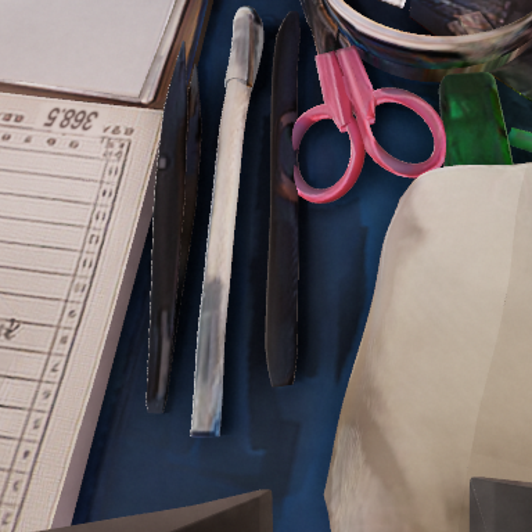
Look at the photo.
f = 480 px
Prompt: aligned with the black pen at <281, 262> within 4 cm? True or false?
Response: False

Prompt: lateral offset of the small pink scissors at <333, 56> from the gripper fingers in cm?
Response: Left: 0.9 cm

Prompt: if the hand moves 20 cm straight ahead, does it still fall short of the tape roll
True or false?
Response: False

Prompt: What is the white pen at <229, 178>'s position relative to the fingertips, in the tool frame in cm?
Response: Left: 4.2 cm, up: 8.1 cm, forward: 5.5 cm

Prompt: Is the fingertip distance to the slim black tapered utensil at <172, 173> shorter than 20 cm? True or false?
Response: True

Prompt: How far off is the green lighter from whoever took this picture in cm?
Response: About 15.9 cm

Prompt: Say the move that gets the fingers lined up with the green lighter. I need it in cm.
Response: Right: 3.4 cm, up: 10.5 cm

